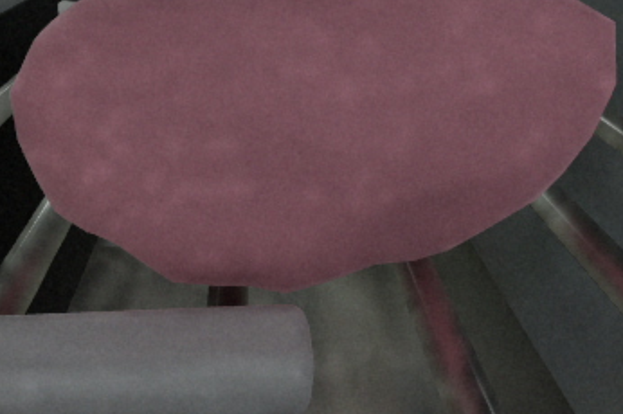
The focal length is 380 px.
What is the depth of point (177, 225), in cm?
7.8
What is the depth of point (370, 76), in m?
0.069
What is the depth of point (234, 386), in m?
0.072
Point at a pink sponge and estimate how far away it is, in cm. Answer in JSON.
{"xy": [285, 103], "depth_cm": 6.5}
